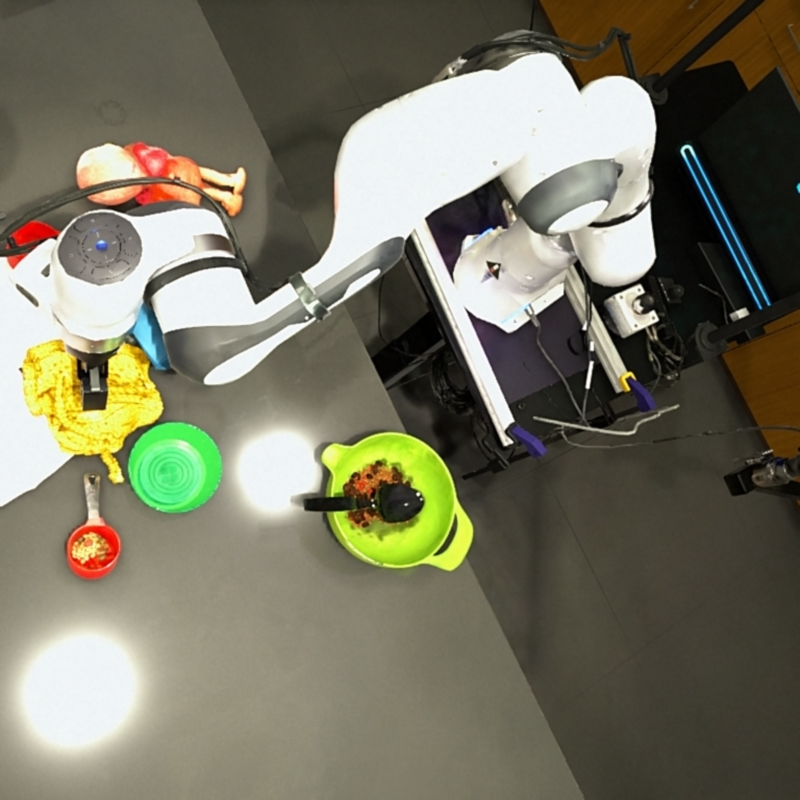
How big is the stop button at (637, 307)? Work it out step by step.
Actual span ≈ 10.5 cm
Edges: (606, 323), (656, 298)
Apparent span = √((656 - 606)² + (323 - 298)²) = 56 px
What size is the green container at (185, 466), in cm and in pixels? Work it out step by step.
Actual span ≈ 11.9 cm
Edges: (128, 467), (221, 467)
Apparent span = 221 - 128 = 93 px
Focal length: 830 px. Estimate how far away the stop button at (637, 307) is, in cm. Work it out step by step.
Depth = focal length · actual span / apparent span = 830 · 10.5 / 56 = 155.6 cm
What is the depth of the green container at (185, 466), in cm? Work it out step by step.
Depth = focal length · actual span / apparent span = 830 · 11.9 / 93 = 106.2 cm
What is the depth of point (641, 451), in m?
2.61
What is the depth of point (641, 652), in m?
2.42
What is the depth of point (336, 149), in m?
2.44
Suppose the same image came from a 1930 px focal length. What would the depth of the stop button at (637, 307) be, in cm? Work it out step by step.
Depth = focal length · actual span / apparent span = 1930 · 10.5 / 56 = 361.9 cm
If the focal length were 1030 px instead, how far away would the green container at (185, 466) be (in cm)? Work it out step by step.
Depth = focal length · actual span / apparent span = 1030 · 11.9 / 93 = 131.8 cm
